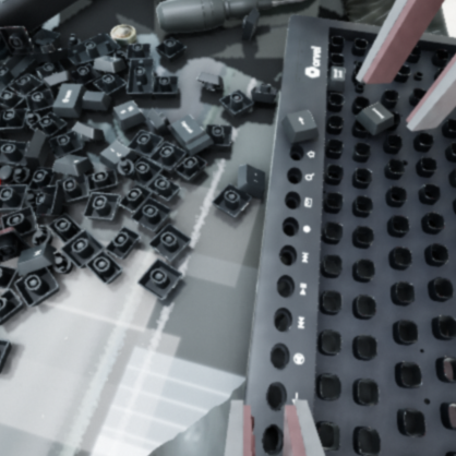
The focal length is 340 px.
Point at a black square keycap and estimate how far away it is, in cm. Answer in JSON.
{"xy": [15, 39], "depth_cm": 24.4}
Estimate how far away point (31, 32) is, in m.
0.27
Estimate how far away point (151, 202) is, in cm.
20.2
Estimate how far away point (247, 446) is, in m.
0.08
